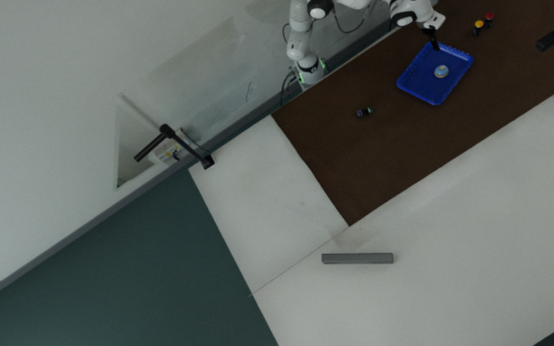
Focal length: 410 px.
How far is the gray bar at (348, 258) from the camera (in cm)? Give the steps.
Physical size ≈ 31.8 cm
Opposite edges: (321, 259), (393, 258)
Size in the image = √((393 - 321)² + (259 - 258)²) = 72 px
Distance from the camera = focal length × physical size / size in the image = 410 × 31.8 / 72 = 181.1 cm
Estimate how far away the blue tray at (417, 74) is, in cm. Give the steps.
Physical size ≈ 33.5 cm
Opposite edges: (415, 96), (452, 47)
Size in the image = √((452 - 415)² + (96 - 47)²) = 61 px
Distance from the camera = focal length × physical size / size in the image = 410 × 33.5 / 61 = 225.2 cm
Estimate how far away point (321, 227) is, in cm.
200.2
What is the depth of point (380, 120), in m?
2.120
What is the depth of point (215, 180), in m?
2.273
